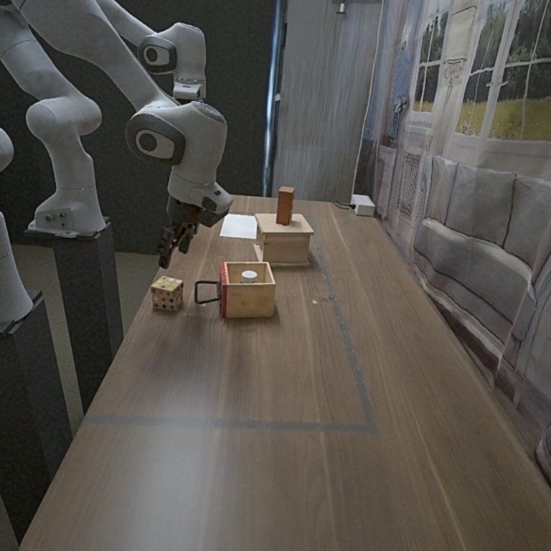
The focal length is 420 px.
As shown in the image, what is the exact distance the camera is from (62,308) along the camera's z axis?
8.022 ft

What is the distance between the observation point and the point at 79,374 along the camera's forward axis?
1.554 meters

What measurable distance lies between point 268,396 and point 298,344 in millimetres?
173

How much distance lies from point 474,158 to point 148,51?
33.74 inches

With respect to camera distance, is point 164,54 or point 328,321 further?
point 164,54

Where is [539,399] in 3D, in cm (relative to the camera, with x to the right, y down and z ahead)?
(43.6, 20.6, 69.0)

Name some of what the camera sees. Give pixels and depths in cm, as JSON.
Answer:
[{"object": "brown block", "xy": [282, 208], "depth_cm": 119.9}, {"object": "drawer", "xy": [237, 299], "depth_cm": 95.2}, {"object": "wooden box", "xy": [274, 237], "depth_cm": 118.2}, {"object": "white box", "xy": [363, 206], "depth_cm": 166.7}, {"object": "wooden puzzle cube", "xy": [168, 289], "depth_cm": 95.3}]

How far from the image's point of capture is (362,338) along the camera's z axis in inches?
37.09

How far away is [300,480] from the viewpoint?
61.6cm

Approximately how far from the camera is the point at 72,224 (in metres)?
1.280

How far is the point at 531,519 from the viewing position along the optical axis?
592 mm

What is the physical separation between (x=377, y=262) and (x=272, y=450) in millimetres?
795

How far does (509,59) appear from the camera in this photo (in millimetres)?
771

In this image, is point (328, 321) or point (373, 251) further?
point (373, 251)

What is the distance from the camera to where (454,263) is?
100.7 cm

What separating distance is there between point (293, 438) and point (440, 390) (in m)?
0.322

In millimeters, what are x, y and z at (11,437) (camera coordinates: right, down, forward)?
(-633, 388, 1001)

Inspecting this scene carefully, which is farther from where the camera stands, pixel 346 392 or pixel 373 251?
pixel 373 251
